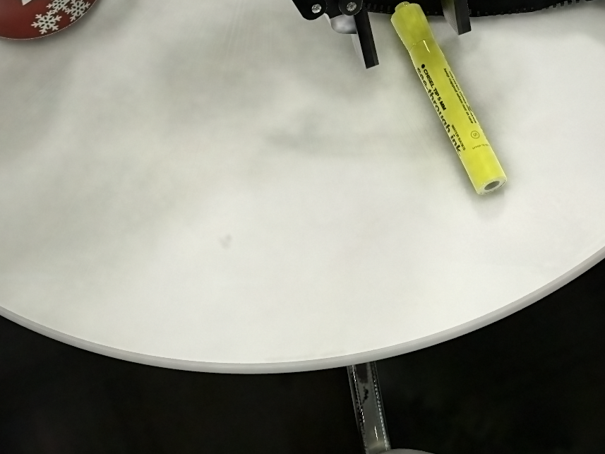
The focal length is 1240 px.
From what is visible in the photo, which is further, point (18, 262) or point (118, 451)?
point (118, 451)

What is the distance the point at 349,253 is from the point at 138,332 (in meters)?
0.118

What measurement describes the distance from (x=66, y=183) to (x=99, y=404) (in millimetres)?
721

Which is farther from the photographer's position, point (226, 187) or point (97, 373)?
point (97, 373)

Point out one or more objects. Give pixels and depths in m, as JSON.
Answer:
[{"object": "yellow marker", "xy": [425, 54], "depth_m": 0.670}]

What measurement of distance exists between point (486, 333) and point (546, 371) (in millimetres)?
76

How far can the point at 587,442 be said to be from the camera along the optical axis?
50.93 inches

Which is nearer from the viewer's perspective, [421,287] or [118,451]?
[421,287]

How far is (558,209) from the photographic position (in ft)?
2.123

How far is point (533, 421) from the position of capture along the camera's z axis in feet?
4.290

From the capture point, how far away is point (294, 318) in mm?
639

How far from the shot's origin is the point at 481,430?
131.0 cm

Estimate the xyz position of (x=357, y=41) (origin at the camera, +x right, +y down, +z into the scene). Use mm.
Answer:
(30, -100, 662)

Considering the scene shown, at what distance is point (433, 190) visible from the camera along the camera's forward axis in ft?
2.159

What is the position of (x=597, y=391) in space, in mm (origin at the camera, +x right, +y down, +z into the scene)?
(313, 174, 1313)

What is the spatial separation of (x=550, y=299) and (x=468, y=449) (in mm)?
190

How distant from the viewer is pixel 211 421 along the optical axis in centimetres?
134.3

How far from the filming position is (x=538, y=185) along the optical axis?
0.653 meters
